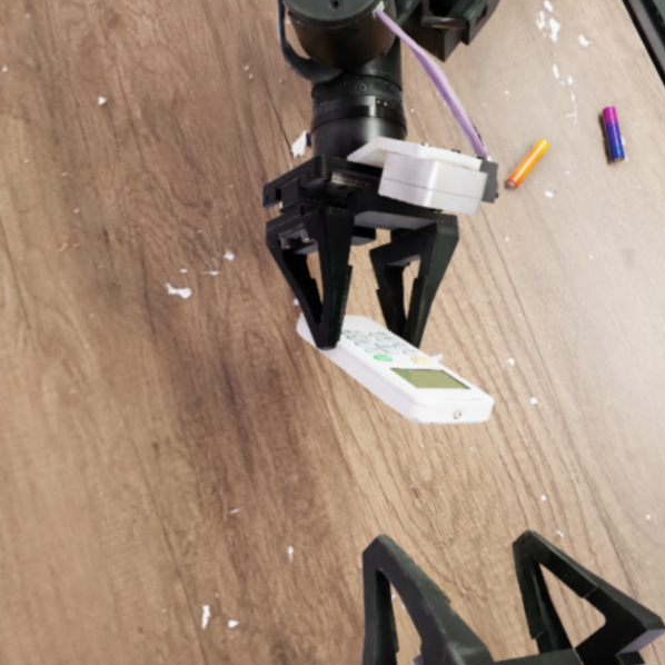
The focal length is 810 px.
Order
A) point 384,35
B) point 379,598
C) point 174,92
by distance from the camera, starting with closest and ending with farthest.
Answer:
point 379,598
point 384,35
point 174,92

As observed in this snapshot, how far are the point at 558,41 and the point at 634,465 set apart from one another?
1.123 feet

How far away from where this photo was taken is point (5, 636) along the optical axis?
1.851 ft

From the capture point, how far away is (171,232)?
2.066 feet

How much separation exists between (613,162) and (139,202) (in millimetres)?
370

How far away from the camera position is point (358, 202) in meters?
0.45

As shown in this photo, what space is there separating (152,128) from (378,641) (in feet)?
1.51

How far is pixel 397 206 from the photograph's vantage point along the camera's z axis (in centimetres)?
45.8

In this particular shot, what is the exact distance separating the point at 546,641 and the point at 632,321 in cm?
27.5

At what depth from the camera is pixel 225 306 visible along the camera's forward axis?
2.009 feet

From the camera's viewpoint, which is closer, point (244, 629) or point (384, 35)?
point (384, 35)

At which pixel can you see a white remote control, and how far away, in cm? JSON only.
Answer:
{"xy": [386, 365], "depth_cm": 43.0}

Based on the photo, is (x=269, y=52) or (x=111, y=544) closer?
(x=111, y=544)

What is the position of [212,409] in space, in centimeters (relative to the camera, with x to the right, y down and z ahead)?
(-8.7, 5.6, 59.4)

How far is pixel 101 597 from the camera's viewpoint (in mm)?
566

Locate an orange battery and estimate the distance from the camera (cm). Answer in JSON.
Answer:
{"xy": [514, 178], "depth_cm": 61.2}

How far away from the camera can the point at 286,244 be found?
467 mm

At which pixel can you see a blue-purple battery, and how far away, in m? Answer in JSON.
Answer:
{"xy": [608, 115], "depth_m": 0.621}

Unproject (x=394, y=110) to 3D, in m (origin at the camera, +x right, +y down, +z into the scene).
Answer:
(0.036, -0.130, 0.473)

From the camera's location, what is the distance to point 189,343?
60.7cm
